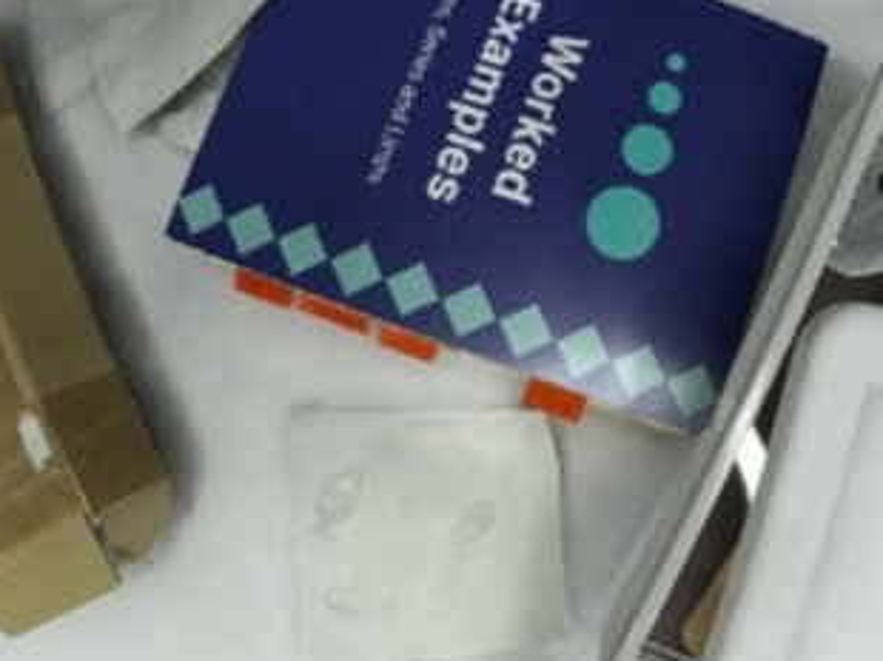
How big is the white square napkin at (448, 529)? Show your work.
Actual size ~ 12.4 cm
Endpoints: (296, 539), (560, 523)
Size in the image = sqrt((560 - 296)**2 + (539 - 523)**2) = 264 px
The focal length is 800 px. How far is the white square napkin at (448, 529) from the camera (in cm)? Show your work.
Distance = focal length * actual size / size in the image = 800 * 12.4 / 264 = 37.6 cm
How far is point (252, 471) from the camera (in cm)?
35.8
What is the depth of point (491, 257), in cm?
31.9
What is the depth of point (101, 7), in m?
0.360
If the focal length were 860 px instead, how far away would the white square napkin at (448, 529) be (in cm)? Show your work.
Distance = focal length * actual size / size in the image = 860 * 12.4 / 264 = 40.4 cm
